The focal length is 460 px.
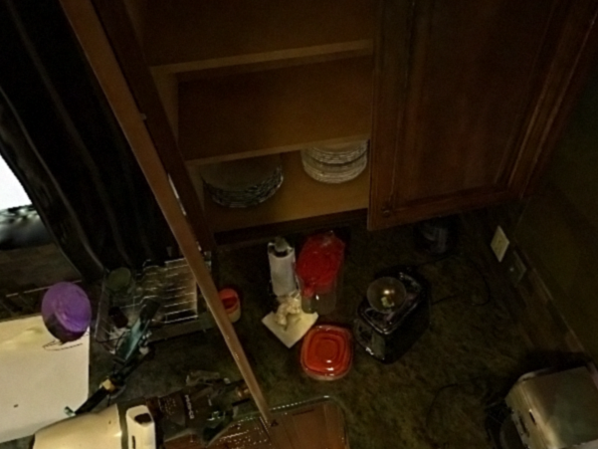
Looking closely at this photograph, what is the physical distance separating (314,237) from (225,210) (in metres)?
0.374

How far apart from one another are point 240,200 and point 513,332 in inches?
40.83

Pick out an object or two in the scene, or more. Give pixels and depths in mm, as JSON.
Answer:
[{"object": "white paper towel roll", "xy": [286, 283], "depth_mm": 1627}, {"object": "plastic container", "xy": [334, 357], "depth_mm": 1473}, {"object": "pitcher", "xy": [324, 306], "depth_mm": 1594}]

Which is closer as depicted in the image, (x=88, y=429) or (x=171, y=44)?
(x=88, y=429)

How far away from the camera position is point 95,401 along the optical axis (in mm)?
1240

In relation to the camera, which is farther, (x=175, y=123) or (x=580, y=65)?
(x=175, y=123)

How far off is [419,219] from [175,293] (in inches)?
37.91

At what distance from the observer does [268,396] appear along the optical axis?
1.521 m

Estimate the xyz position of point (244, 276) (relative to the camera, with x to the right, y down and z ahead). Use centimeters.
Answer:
(-20.2, 18.7, 179.3)

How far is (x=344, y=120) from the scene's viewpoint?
3.578 feet

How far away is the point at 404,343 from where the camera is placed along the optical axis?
1493 millimetres

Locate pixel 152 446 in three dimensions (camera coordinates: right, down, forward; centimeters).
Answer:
(-22.4, 34.0, 77.4)

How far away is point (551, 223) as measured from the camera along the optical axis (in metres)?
1.229

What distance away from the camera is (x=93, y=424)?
792 millimetres

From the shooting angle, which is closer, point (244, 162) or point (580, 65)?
point (580, 65)

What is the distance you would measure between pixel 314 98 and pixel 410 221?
42.1cm

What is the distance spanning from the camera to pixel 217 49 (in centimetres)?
87.0

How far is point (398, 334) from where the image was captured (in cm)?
142.1
